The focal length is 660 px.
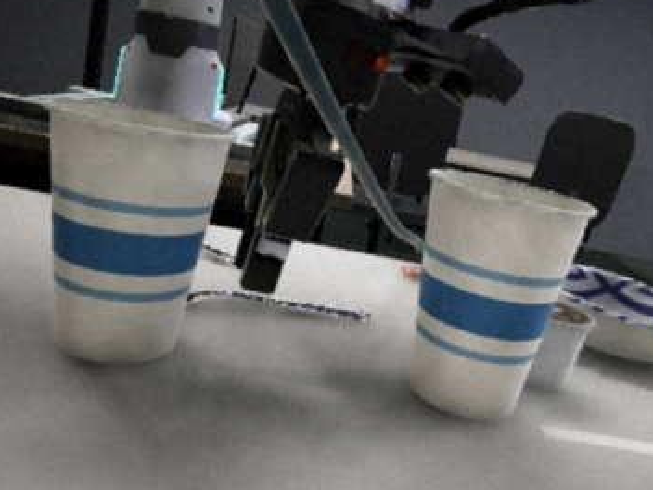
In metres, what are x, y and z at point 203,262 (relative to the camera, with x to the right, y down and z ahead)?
(-0.092, 0.013, 0.501)

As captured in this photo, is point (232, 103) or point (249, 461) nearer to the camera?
point (249, 461)

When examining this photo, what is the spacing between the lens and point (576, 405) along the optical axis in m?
0.370

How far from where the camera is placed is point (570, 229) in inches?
11.88

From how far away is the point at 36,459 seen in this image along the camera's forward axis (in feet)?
0.801

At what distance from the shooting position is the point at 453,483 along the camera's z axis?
272 mm

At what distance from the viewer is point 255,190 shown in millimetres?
426

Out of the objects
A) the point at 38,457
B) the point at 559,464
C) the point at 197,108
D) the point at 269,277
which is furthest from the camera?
the point at 197,108

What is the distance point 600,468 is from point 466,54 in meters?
0.225

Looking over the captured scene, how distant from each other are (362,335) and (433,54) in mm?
179

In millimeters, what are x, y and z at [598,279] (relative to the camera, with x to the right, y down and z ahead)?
(239, 30, 561)

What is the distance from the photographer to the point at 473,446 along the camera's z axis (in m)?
0.305

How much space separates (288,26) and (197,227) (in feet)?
0.479

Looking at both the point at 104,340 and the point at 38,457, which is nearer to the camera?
the point at 38,457

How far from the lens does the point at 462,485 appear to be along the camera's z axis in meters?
0.272

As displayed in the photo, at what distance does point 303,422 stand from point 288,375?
0.045 m

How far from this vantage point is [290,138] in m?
0.376
